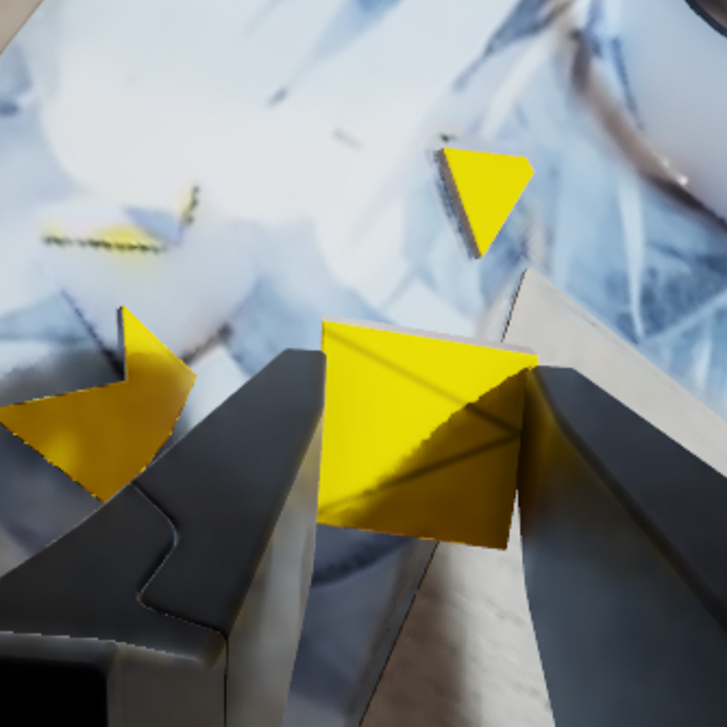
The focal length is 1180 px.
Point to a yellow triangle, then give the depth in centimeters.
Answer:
[484, 181], 22.5 centimeters

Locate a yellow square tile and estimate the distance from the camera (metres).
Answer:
(410,473), 0.114 metres

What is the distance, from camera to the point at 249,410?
0.093m

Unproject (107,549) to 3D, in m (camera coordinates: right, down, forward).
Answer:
(-0.015, 0.011, 0.070)

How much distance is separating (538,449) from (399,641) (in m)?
0.125

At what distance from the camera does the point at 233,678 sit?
0.067m

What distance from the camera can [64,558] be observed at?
0.068 meters

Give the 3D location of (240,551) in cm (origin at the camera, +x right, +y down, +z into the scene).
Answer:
(-0.7, 1.1, 7.1)

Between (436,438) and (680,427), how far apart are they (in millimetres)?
138

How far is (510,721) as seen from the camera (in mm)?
227

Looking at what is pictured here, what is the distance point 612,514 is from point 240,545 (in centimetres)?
2.9

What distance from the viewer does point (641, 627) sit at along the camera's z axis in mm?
81

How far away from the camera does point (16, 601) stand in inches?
2.50

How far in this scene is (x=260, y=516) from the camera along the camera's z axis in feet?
0.249

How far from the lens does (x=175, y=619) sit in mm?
63
